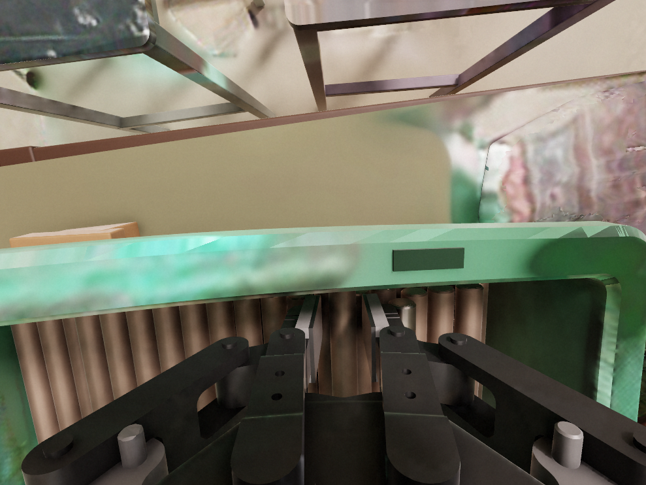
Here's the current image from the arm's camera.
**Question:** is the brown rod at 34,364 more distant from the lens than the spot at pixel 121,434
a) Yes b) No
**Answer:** a

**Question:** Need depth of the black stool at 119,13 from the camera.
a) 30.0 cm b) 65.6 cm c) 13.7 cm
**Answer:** a

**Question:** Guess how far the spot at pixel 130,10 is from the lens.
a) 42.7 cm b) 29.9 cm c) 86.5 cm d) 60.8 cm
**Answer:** b

